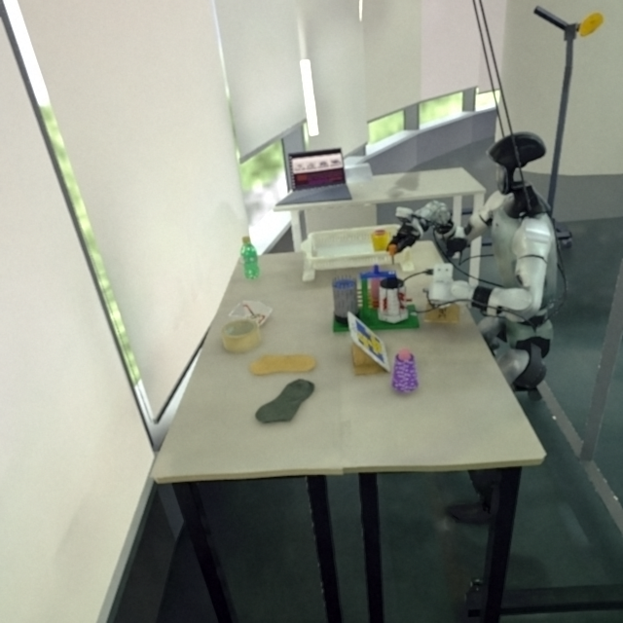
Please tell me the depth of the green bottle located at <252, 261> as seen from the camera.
1.80 metres.
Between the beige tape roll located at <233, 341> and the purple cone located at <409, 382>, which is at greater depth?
The beige tape roll.
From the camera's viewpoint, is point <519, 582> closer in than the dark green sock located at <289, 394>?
No.
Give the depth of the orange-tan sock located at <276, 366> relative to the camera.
1.31 metres.
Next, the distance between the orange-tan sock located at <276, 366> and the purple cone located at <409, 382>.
0.36 metres.
